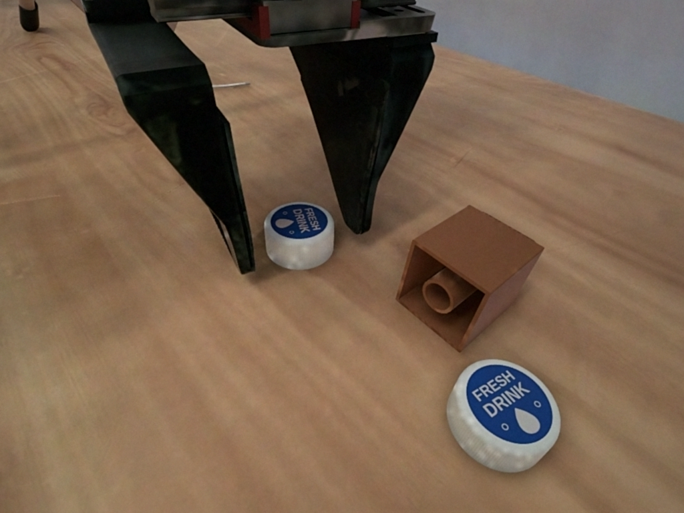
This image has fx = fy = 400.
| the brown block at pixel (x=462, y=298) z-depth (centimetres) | 14 |
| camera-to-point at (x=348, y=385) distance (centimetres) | 13 |
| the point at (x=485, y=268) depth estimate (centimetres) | 13 |
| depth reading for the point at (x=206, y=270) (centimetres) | 17 |
